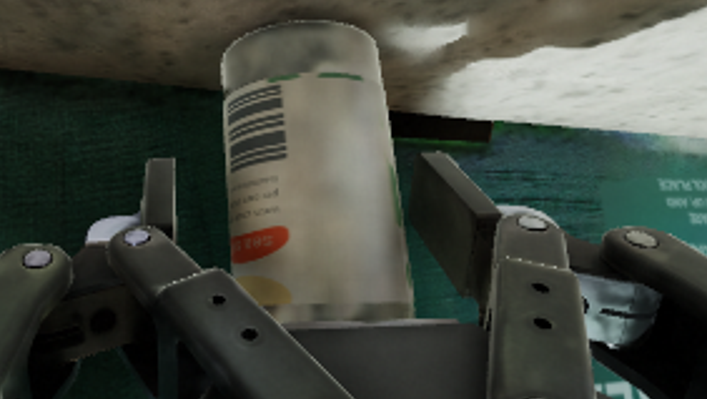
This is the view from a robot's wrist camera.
[request] Where along the depth axis is the point at column 116, row 164, counting from the camera, in m? Tell me briefly.
[reply] 0.169 m.
[request] Where along the depth axis is the point at column 204, row 136, counting from the camera, in m? Tell me briefly.
[reply] Roughly 0.187 m.
[request] The point at column 417, row 375 is it farther from camera than the point at column 617, row 61? True or false?
[reply] false
[request] what is distance of the point at column 21, row 277 to the camera
Measure in m. Tell me briefly.
[reply] Somewhere near 0.097 m.
[request] How far off is the point at column 131, row 111 from whoever took this picture, in m? Answer in a sentence.
[reply] It's roughly 0.175 m from the lens.
[request] Can you tell how far the point at column 43, row 372 is from the camera, in m? Tell me briefly.
[reply] Approximately 0.108 m.
